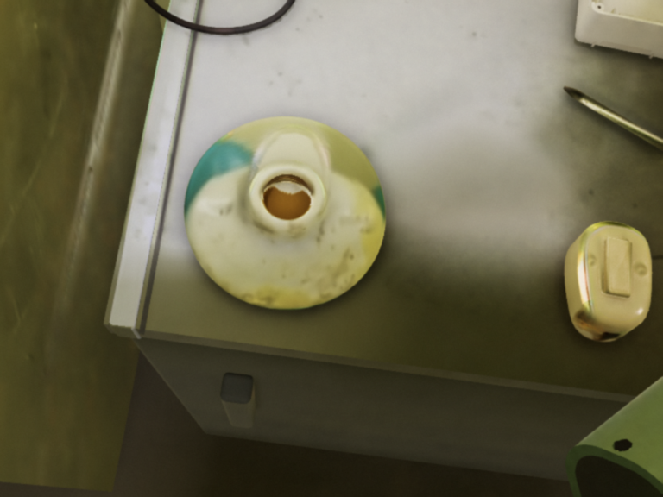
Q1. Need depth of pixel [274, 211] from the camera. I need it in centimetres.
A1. About 47 cm

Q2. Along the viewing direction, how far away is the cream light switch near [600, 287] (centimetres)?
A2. About 45 cm

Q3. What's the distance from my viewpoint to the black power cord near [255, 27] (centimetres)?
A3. About 51 cm

